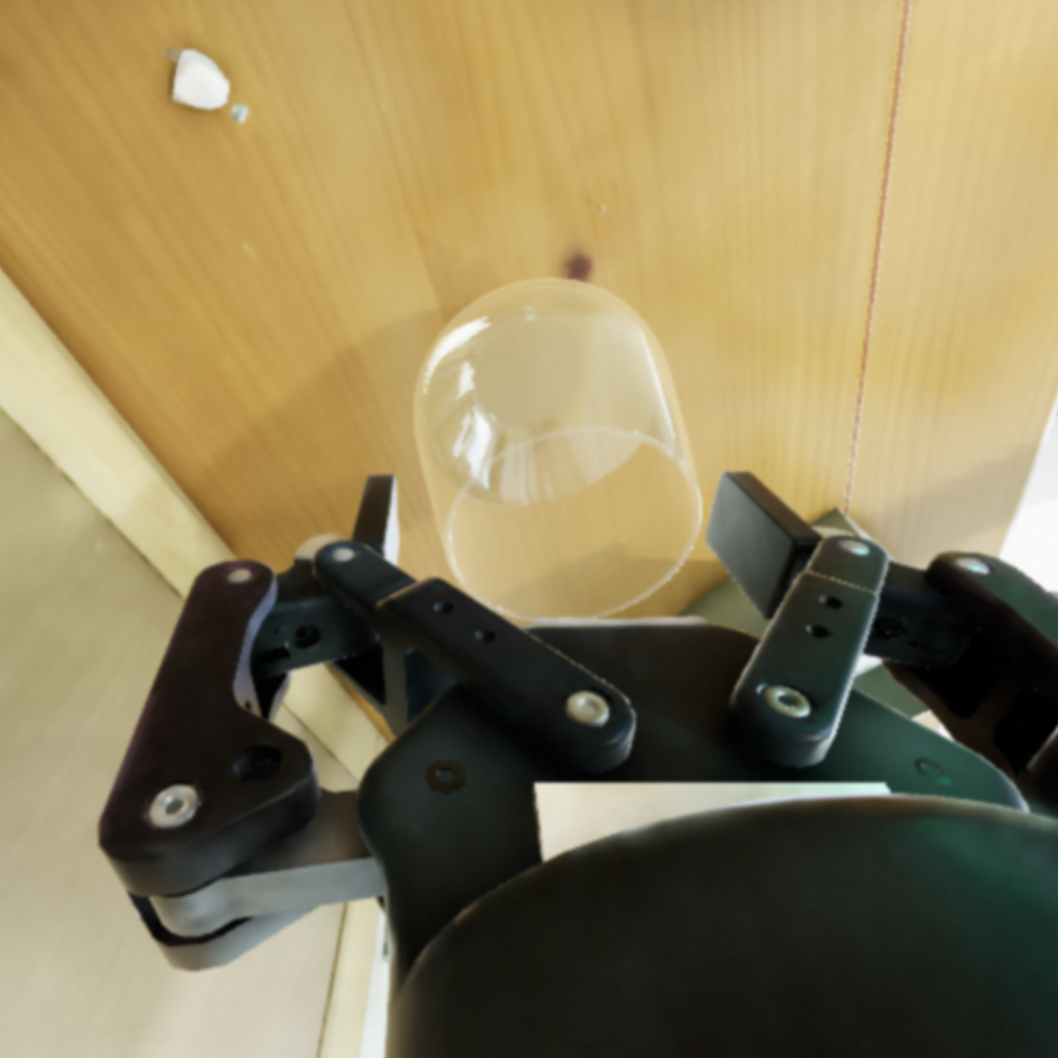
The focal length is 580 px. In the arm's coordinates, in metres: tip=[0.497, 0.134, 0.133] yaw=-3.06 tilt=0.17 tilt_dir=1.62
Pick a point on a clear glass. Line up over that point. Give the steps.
Clear glass: pixel (510, 487)
Where the gripper would land: (517, 361)
Gap right in the image ~ -0.002 m
Gap up in the image ~ -0.046 m
Image right, in the arm's axes = (cos(yaw), sin(yaw)) = (cos(-3.06), sin(-3.06)) = (-0.997, -0.082)
Image up, in the arm's axes = (-sin(yaw), cos(yaw)) = (0.082, -0.997)
Move = gap right * image right + gap up * image up = -0.002 * (-0.997, -0.082) + (-0.046) * (0.082, -0.997) = (-0.002, 0.046) m
New position = tip + move = (0.497, 0.134) + (-0.002, 0.046) = (0.495, 0.180) m
Distance to move = sqrt((-0.002)**2 + 0.046**2) = 0.046 m
Lined up to begin with (within 0.02 m)? 0.046 >= 0.02, so no
